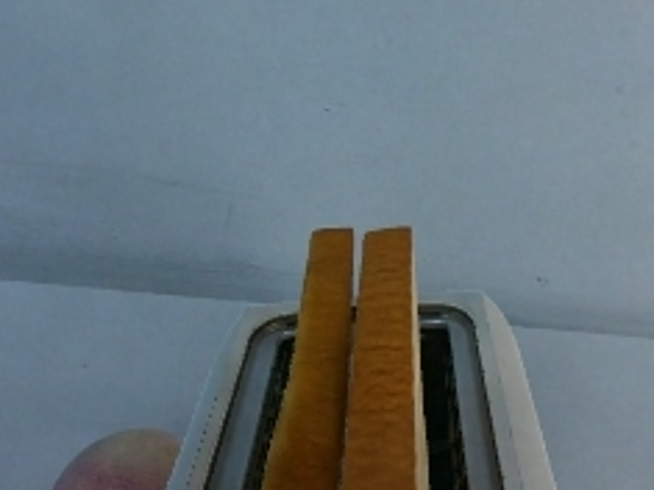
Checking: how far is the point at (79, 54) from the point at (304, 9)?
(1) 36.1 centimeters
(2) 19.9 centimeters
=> 2
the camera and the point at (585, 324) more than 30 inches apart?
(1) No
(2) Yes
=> 1
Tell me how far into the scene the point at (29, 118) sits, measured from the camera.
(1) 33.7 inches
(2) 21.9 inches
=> 2
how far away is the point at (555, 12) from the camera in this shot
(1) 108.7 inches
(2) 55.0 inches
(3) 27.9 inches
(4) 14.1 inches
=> 4
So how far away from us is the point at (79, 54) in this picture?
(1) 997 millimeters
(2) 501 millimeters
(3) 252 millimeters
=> 2
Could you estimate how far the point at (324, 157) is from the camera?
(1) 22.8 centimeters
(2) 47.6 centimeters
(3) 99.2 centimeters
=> 2
